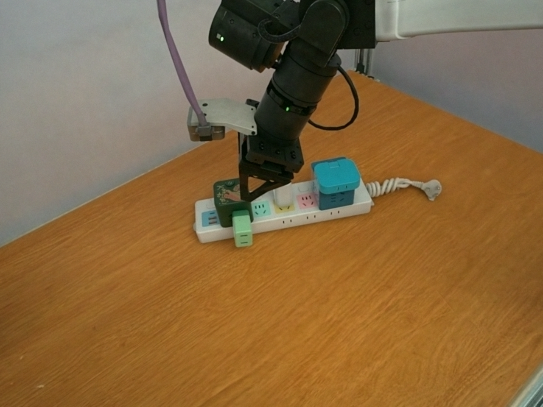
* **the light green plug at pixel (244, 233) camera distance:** 56.6 cm.
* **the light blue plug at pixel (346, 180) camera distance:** 56.6 cm.
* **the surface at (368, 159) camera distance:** 75.2 cm.
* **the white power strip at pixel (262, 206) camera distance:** 65.2 cm.
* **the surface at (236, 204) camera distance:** 58.5 cm.
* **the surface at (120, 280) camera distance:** 60.4 cm.
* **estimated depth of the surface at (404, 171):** 71.9 cm.
